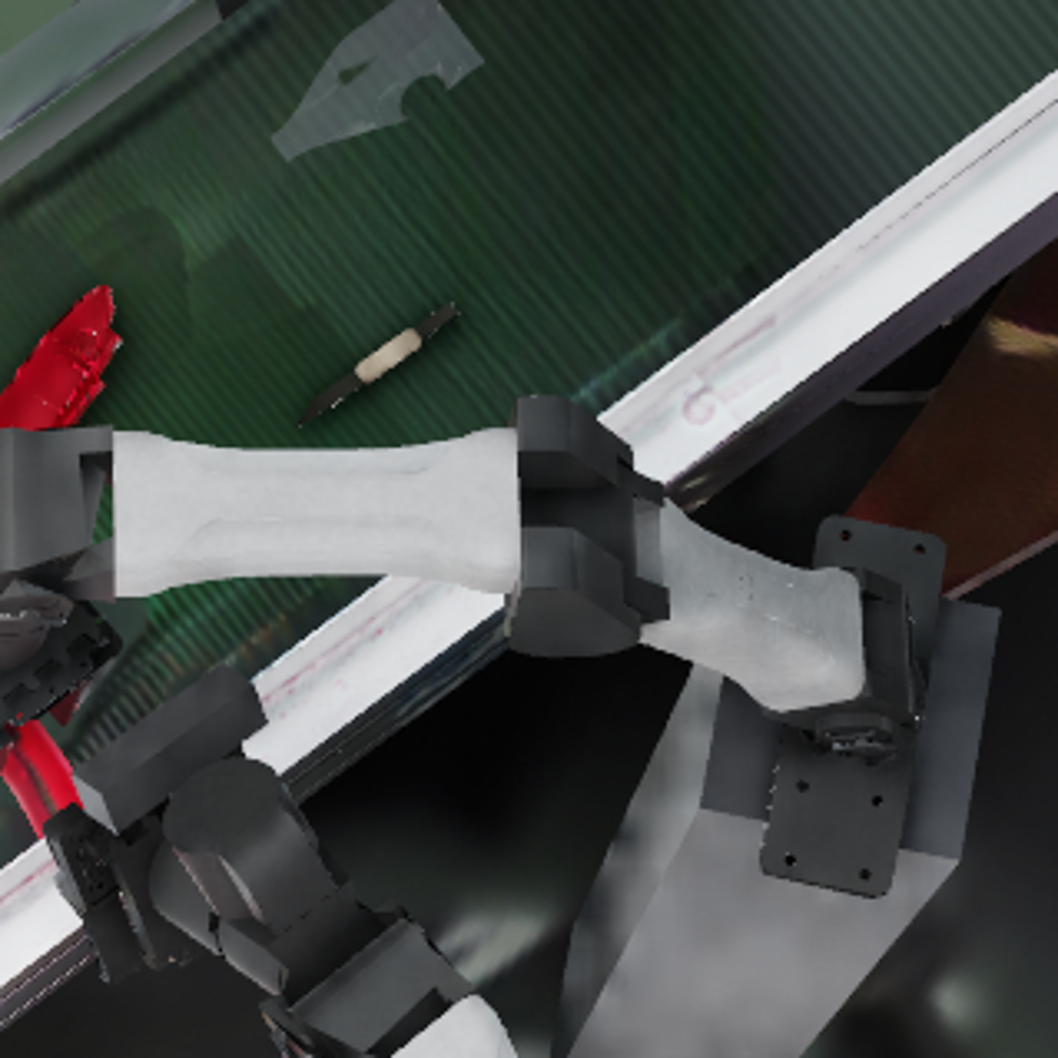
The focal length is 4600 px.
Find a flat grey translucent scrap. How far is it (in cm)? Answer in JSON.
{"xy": [409, 51], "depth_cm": 244.0}
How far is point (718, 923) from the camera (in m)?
2.67
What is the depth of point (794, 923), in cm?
263.5
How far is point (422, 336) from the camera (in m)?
2.41
